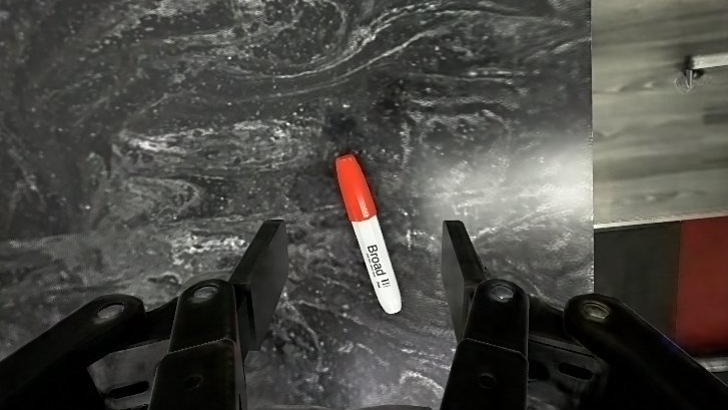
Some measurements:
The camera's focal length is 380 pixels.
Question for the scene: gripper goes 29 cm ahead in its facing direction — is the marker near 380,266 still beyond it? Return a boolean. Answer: false
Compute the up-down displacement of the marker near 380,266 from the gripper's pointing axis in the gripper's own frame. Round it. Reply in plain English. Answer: The marker near 380,266 is 10 cm down.
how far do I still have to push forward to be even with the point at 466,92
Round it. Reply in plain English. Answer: 16 cm ahead.
